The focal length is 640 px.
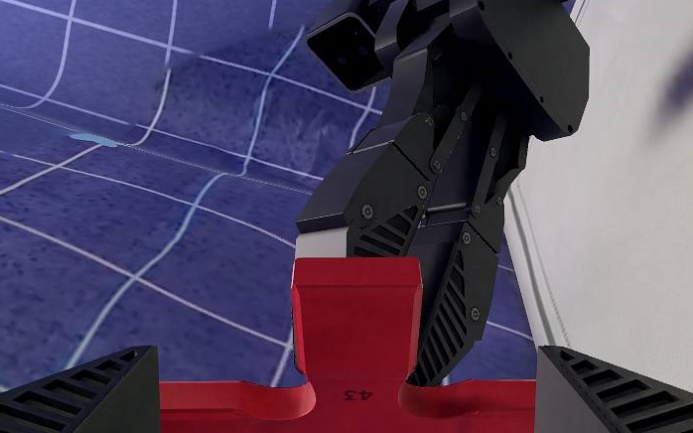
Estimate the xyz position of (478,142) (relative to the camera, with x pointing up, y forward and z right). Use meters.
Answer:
(0.030, 0.256, 0.053)

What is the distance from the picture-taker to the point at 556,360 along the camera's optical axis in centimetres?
10.6

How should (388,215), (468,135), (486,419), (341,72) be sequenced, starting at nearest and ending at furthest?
(486,419), (388,215), (468,135), (341,72)

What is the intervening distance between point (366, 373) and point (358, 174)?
6.9 cm

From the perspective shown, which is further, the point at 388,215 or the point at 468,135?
the point at 468,135

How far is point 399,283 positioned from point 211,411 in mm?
70

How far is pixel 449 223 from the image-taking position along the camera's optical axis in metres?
0.24

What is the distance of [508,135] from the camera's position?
272 mm

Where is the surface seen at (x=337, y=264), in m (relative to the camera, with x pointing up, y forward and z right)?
(-0.012, 0.153, -0.002)

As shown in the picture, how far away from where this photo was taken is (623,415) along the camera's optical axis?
89 mm

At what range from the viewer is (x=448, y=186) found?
254mm

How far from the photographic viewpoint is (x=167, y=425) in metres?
0.18

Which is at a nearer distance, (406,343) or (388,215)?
(406,343)

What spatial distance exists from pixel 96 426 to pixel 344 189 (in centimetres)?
12.9

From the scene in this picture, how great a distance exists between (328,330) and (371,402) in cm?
3.3

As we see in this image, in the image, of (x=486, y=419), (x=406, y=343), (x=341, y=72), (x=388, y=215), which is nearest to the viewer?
(x=406, y=343)

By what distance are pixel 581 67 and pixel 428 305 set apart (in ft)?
0.45

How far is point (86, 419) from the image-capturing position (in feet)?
0.28

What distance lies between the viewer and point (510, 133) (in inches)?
10.77

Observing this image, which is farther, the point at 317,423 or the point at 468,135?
the point at 468,135

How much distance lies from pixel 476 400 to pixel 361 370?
38mm

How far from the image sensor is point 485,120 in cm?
26.1

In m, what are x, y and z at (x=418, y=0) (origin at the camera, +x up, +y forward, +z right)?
(0.091, 0.269, 0.030)
